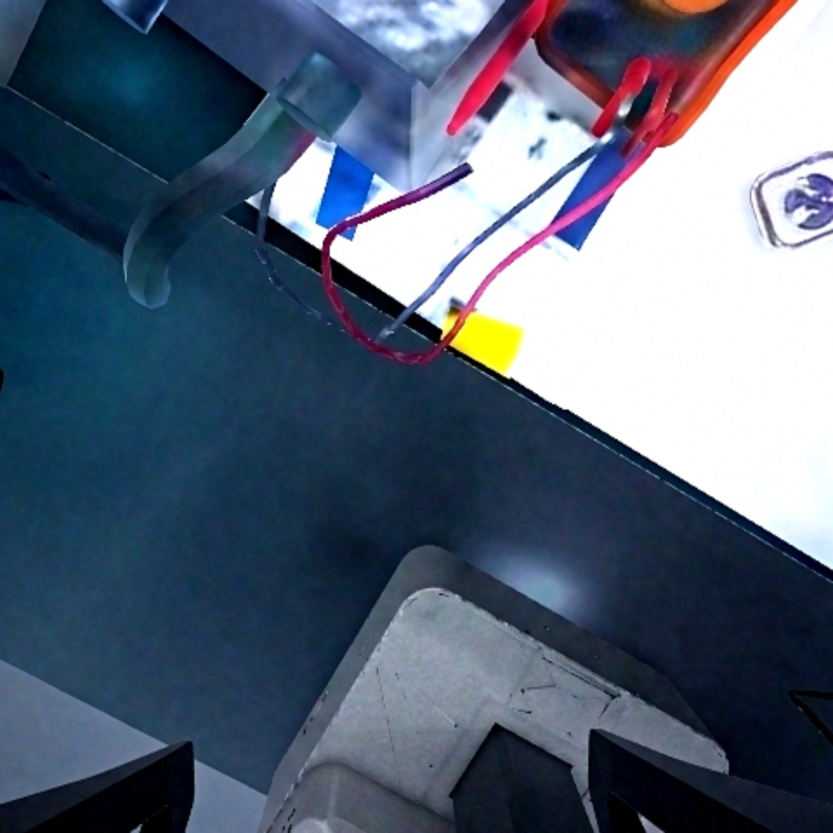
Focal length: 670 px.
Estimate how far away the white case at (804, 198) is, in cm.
31.2
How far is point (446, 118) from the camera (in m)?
0.27
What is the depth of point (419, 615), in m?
0.88
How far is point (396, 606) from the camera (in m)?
0.90
